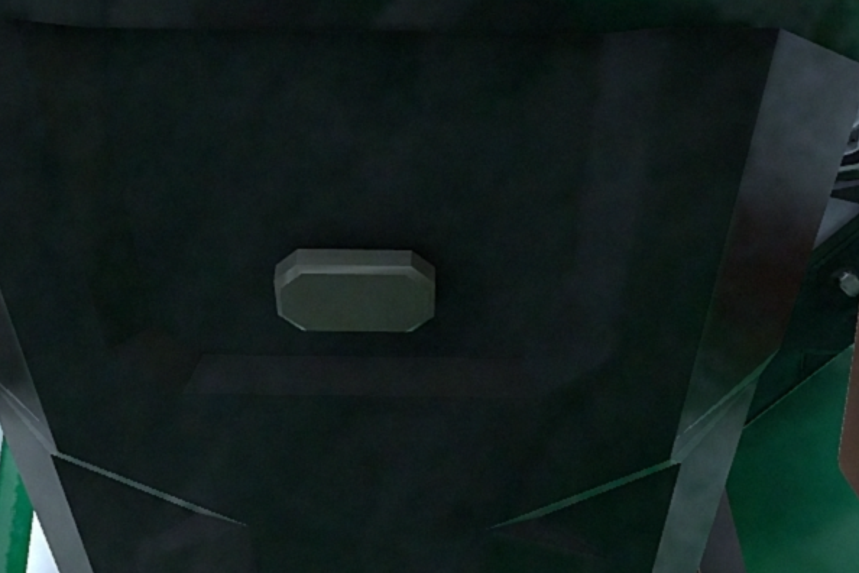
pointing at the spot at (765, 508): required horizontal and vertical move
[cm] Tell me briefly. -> Roughly 10.2 cm right and 14.7 cm down.
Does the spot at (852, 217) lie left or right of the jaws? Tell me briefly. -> From what I can see, right.
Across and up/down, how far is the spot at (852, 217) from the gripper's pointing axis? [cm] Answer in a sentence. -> The gripper should go 11.8 cm right and 6.2 cm down.
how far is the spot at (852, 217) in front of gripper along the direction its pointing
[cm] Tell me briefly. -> 24.4 cm or so.
